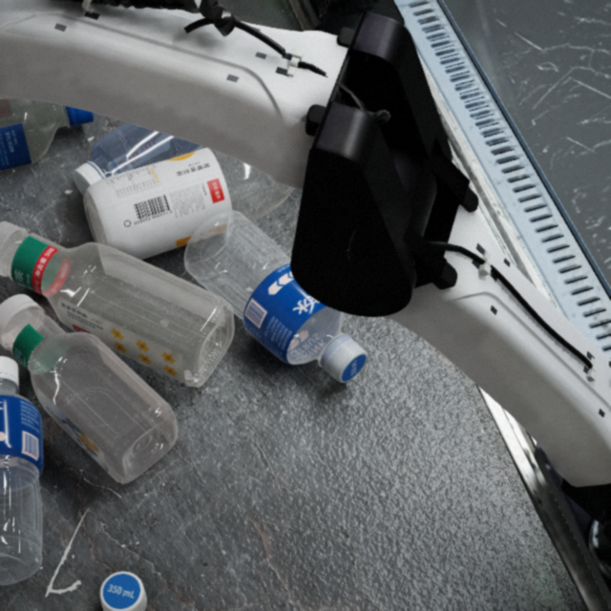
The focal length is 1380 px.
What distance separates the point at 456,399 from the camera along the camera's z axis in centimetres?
103.3

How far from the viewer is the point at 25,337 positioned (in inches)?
39.70

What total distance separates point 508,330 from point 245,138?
0.185 meters

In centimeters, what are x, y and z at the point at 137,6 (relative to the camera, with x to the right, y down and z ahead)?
(-7.9, -14.1, 64.9)

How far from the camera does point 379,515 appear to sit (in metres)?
0.980

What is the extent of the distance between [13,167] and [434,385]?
1.307 feet

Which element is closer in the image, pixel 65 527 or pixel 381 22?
pixel 381 22

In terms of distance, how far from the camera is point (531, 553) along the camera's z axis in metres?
0.964

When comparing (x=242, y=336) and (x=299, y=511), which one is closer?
(x=299, y=511)

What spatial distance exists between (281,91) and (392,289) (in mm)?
119

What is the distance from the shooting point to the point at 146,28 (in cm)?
65.2

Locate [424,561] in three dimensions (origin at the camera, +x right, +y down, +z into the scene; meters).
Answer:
(0.083, 0.178, 0.960)

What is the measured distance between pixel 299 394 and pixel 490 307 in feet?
1.069

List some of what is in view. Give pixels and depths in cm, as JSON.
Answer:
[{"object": "clear plastic bottle", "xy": [158, 301], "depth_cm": 101.2}]

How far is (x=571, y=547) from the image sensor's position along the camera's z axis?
96.6 centimetres

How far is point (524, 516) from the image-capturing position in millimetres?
979

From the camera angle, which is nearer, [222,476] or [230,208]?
[222,476]

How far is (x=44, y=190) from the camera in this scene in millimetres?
1146
